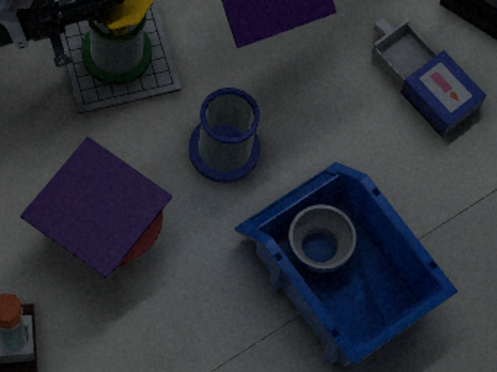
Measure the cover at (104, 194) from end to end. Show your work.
True size ≈ 9.9 cm
Endpoints: (65, 249), (127, 163)
Apparent size = √((127 − 65)² + (249 − 163)²) = 106 px
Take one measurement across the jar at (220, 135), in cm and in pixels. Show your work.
True size ≈ 6.6 cm
Endpoints: (190, 135), (257, 135)
Apparent size = 257 − 190 = 67 px
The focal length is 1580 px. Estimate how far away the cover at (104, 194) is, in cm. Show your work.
Depth = focal length × true size / apparent size = 1580 × 9.9 / 106 = 147.6 cm
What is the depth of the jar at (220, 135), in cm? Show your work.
Depth = focal length × true size / apparent size = 1580 × 6.6 / 67 = 155.6 cm
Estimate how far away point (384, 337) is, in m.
1.415
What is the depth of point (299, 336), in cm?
148.7
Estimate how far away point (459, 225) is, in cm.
155.4
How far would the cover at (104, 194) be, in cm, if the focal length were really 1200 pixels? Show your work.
Depth = focal length × true size / apparent size = 1200 × 9.9 / 106 = 112.1 cm
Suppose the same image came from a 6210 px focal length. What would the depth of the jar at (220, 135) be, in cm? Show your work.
Depth = focal length × true size / apparent size = 6210 × 6.6 / 67 = 611.7 cm
